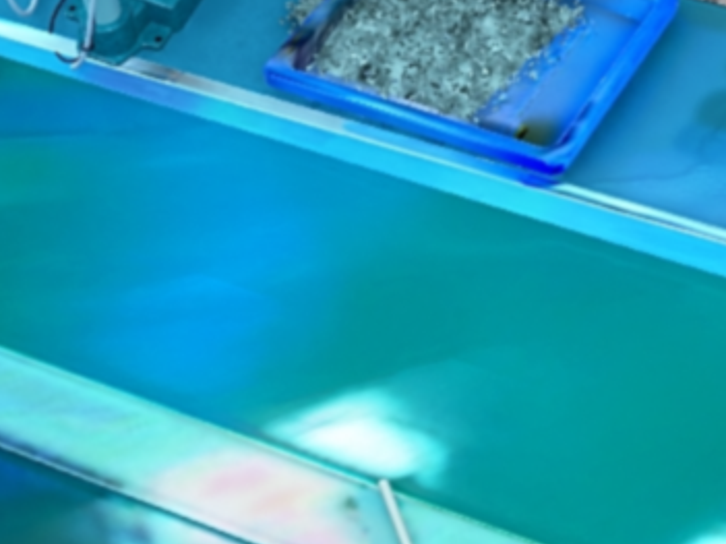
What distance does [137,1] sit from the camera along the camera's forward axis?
4.836 feet

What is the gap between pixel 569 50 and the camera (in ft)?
4.738

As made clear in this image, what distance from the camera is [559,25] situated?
145.8 centimetres

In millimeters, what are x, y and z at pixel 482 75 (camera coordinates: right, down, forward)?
(115, -188, 1426)

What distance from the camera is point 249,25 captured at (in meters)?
1.493

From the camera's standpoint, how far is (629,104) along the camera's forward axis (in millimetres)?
1411

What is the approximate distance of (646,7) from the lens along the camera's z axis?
4.733 feet

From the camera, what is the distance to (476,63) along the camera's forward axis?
1.427m

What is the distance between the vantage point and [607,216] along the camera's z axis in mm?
1345

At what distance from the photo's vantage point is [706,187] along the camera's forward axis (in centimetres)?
135.5

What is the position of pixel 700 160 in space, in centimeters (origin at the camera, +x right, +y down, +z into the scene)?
(31.1, -10.2, 137.2)
